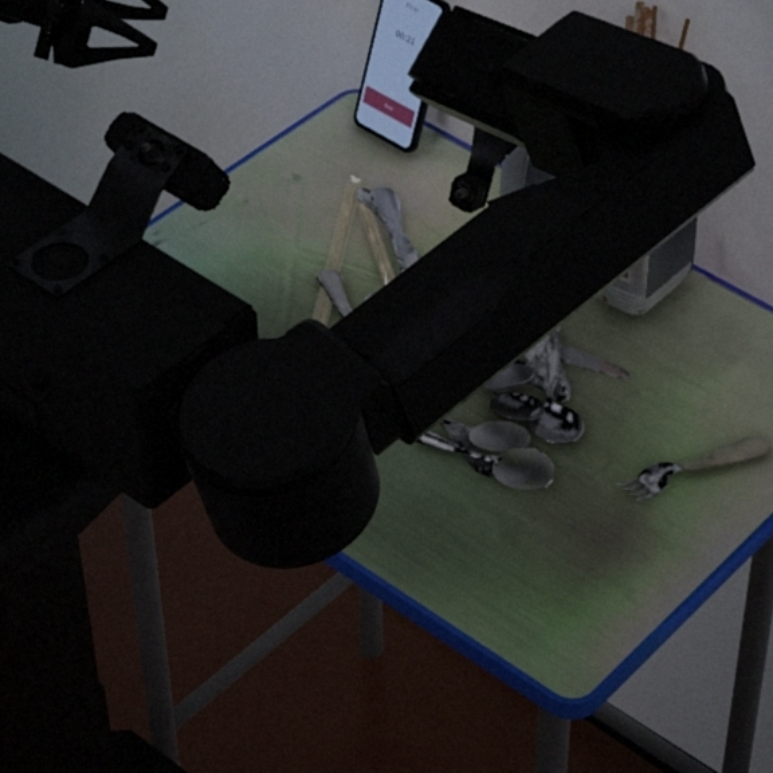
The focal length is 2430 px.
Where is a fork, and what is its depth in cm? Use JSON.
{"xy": [744, 452], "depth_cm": 207.9}
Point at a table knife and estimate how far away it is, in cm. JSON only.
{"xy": [392, 223], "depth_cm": 229.7}
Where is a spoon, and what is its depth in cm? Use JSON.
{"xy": [510, 466], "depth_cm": 206.8}
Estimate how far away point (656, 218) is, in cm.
169.1
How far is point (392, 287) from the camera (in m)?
1.66
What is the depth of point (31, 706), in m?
1.78
